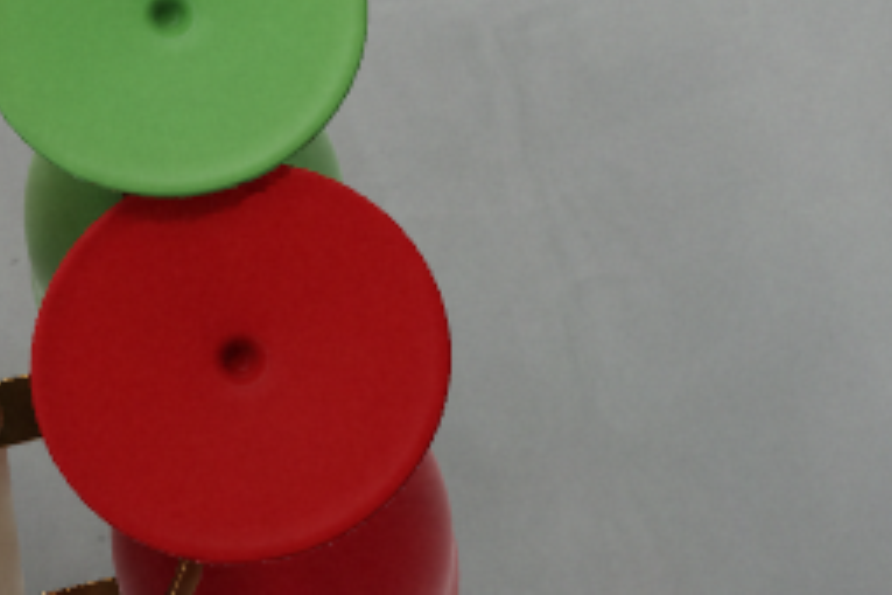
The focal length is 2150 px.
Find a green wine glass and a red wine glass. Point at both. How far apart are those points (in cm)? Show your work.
Green wine glass: at (225, 75), depth ≈ 40.9 cm
Red wine glass: at (183, 428), depth ≈ 38.3 cm
Gap across the image ≈ 6.4 cm
Depth gap = 40.9 − 38.3 = 2.6 cm
Total distance = √(gap across the image² + depth gap²) = √(6.4² + 2.6²) = 6.9 cm
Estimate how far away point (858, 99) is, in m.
0.777
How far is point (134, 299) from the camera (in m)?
0.394
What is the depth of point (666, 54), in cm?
78.0
